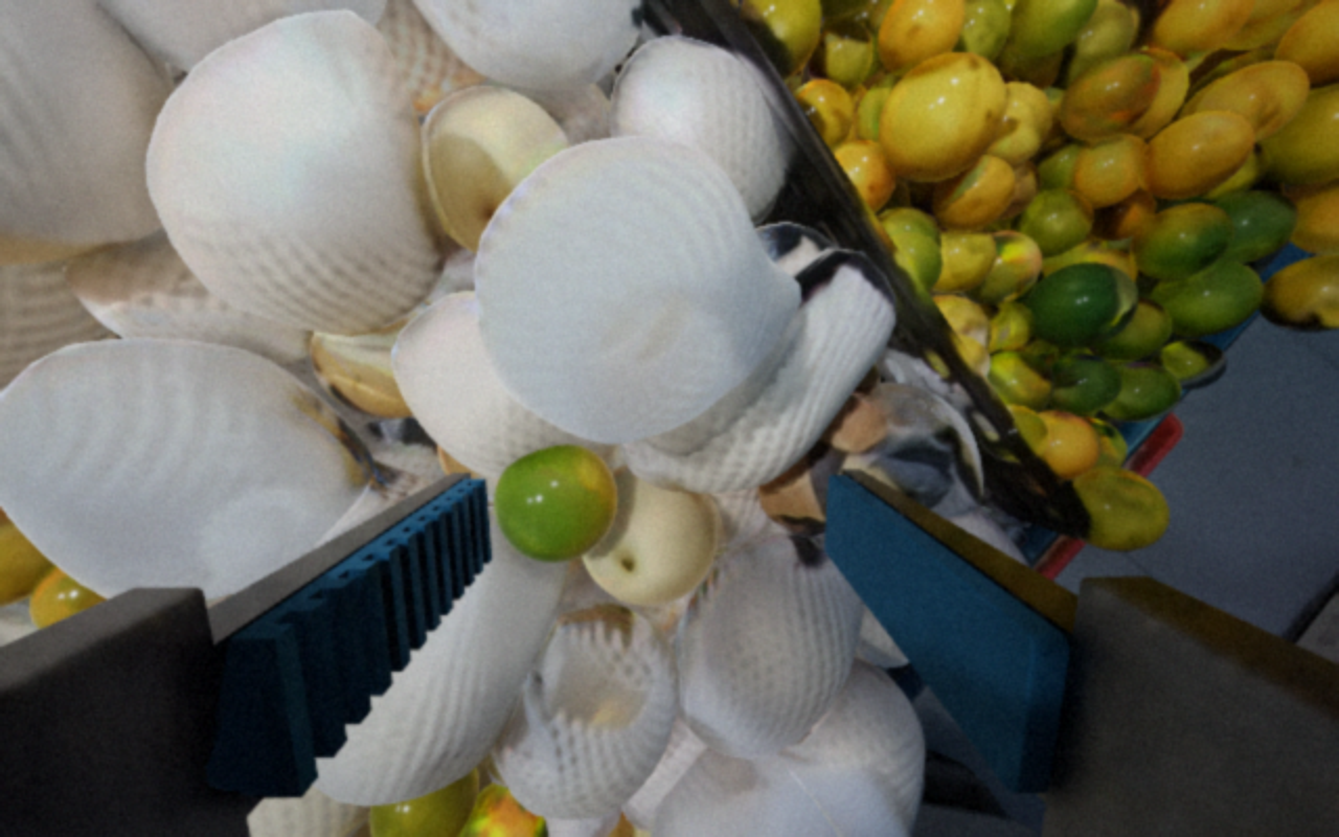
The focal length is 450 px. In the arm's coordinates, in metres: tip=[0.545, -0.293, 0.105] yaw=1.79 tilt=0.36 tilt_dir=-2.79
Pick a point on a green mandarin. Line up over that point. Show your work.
Green mandarin: pixel (570, 478)
Going straight down, the gripper lands at: (677, 507)
Offset right in the image: about -0.045 m
Offset up in the image: about 0.014 m
Image right, in the arm's axes = (cos(yaw), sin(yaw)) = (cos(1.79), sin(1.79)) = (-0.217, 0.976)
Image up, in the arm's axes = (-sin(yaw), cos(yaw)) = (-0.976, -0.217)
Move = offset right * image right + offset up * image up = -0.045 * (-0.217, 0.976) + 0.014 * (-0.976, -0.217) = (-0.004, -0.047) m
New position = tip + move = (0.545, -0.293) + (-0.004, -0.047) = (0.541, -0.340) m
Distance to move = sqrt((-0.004)^2 + (-0.047)^2) = 0.047 m
Lined up already (within 0.02 m)? 0.047 >= 0.02, so no
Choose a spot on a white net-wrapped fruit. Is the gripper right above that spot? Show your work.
White net-wrapped fruit: pixel (576, 291)
Going straight down, the gripper lands at: (677, 507)
Offset right in the image: about -0.022 m
Offset up in the image: about 0.057 m
Image right, in the arm's axes = (cos(yaw), sin(yaw)) = (cos(1.79), sin(1.79)) = (-0.217, 0.976)
Image up, in the arm's axes = (-sin(yaw), cos(yaw)) = (-0.976, -0.217)
Move = offset right * image right + offset up * image up = -0.022 * (-0.217, 0.976) + 0.057 * (-0.976, -0.217) = (-0.051, -0.034) m
New position = tip + move = (0.545, -0.293) + (-0.051, -0.034) = (0.494, -0.327) m
Distance to move = sqrt((-0.051)^2 + (-0.034)^2) = 0.061 m
Lined up (within 0.02 m)? 0.061 >= 0.02, so no
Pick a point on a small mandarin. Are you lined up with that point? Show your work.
Small mandarin: pixel (1120, 91)
Going straight down, the gripper lands at: (677, 507)
Offset right in the image: about 0.275 m
Offset up in the image: about 0.246 m
Image right, in the arm's axes = (cos(yaw), sin(yaw)) = (cos(1.79), sin(1.79)) = (-0.217, 0.976)
Image up, in the arm's axes = (-sin(yaw), cos(yaw)) = (-0.976, -0.217)
Move = offset right * image right + offset up * image up = 0.275 * (-0.217, 0.976) + 0.246 * (-0.976, -0.217) = (-0.300, 0.215) m
New position = tip + move = (0.545, -0.293) + (-0.300, 0.215) = (0.245, -0.078) m
Distance to move = sqrt((-0.300)^2 + 0.215^2) = 0.369 m
Lined up (within 0.02 m)? 0.369 >= 0.02, so no
